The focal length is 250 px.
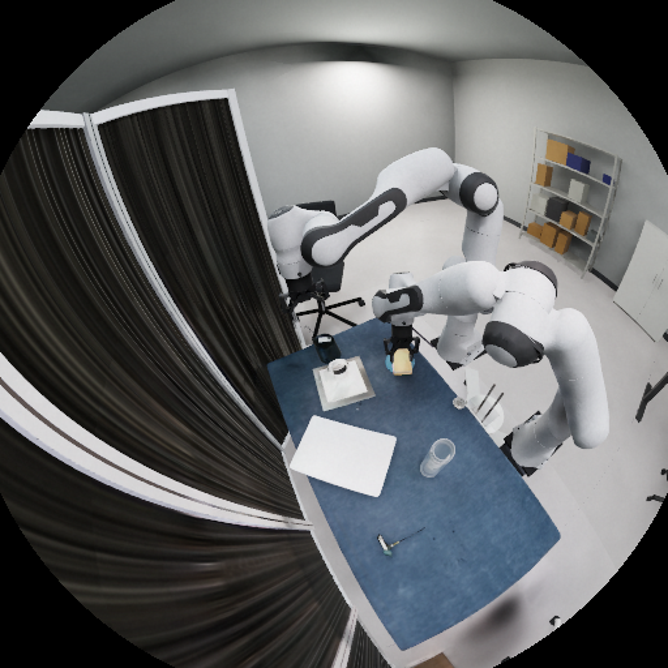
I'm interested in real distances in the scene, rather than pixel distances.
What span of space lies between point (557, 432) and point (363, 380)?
0.688m

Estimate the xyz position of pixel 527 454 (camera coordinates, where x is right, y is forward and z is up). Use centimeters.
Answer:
(59.9, 56.5, -37.3)

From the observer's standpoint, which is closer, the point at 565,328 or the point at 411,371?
the point at 565,328

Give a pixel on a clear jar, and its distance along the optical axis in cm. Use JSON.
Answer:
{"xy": [436, 465], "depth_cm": 54.4}

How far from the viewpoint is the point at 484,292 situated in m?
0.392

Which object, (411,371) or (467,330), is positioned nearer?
(467,330)

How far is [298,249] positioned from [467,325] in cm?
61.1

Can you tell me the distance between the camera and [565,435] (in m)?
0.437

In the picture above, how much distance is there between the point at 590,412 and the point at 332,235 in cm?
66.9

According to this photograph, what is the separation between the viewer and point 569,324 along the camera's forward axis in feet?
0.954

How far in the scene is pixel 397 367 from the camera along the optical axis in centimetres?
91.6

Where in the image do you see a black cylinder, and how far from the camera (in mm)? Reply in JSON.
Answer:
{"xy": [325, 350], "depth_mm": 970}

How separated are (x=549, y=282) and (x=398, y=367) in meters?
0.636

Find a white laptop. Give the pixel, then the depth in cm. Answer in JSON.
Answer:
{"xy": [321, 444], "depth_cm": 76.9}

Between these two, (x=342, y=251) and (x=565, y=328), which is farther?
(x=342, y=251)

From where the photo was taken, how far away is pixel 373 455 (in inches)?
28.29

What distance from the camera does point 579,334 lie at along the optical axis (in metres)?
0.274

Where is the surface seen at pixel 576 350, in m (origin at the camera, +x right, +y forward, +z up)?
(0.395, 0.282, -0.027)

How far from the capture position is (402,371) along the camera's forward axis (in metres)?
0.901

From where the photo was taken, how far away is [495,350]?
36.7 centimetres
